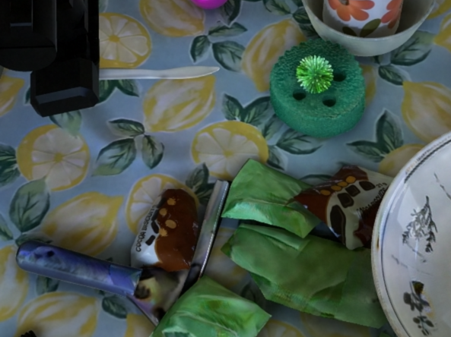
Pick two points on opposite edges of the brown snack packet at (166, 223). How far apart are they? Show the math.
Actual size: about 8.3 cm
Endpoints: (159, 267), (173, 188)
Size in pixels = sqrt((173 - 159)^2 + (267 - 188)^2) = 80 px
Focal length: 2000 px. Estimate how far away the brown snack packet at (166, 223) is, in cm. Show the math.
Distance from the camera = focal length * actual size / size in pixels = 2000 * 8.3 / 80 = 207.5 cm
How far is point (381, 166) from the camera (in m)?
2.03
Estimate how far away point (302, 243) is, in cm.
195.7
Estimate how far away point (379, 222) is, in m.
1.91
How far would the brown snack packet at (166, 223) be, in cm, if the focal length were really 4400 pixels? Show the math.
Distance from the camera = focal length * actual size / size in pixels = 4400 * 8.3 / 80 = 456.5 cm
